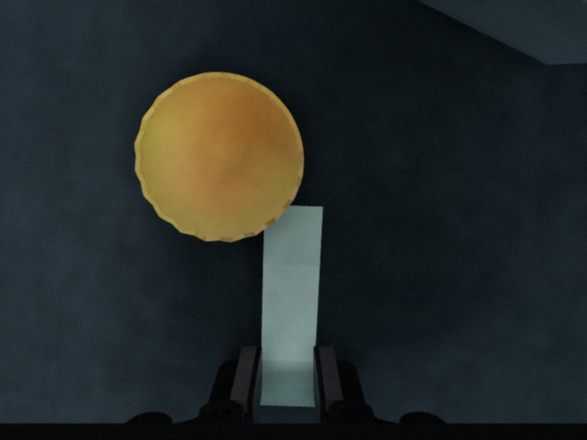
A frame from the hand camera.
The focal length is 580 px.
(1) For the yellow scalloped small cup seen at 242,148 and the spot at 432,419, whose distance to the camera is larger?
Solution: yellow scalloped small cup seen at 242,148
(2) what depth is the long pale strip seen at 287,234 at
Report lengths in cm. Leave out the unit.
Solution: 18.7
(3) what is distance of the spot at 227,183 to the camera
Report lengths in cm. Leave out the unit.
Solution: 18.4
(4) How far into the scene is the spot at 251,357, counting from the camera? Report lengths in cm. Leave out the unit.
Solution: 18.9
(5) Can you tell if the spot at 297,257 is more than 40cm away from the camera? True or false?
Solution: False.
